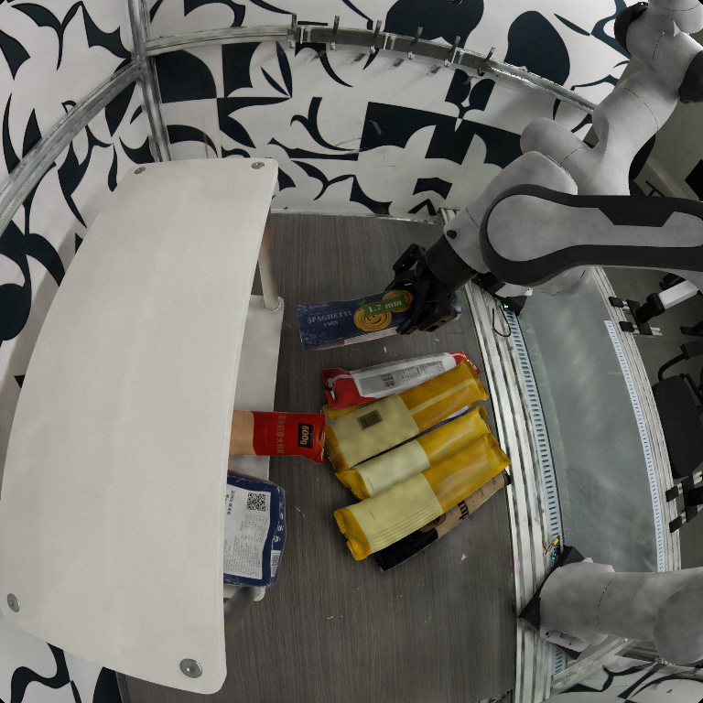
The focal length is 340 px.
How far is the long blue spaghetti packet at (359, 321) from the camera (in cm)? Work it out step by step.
Real size ≈ 6.8 cm
Edge pixels: (355, 299), (363, 341)
Apparent size = √((363 − 355)² + (341 − 299)²) = 43 px
Distance = focal length × real size ÷ apparent size = 340 × 6.8 ÷ 43 = 53.8 cm
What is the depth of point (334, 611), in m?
0.43
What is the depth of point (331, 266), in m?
0.73
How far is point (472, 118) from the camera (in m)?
0.62
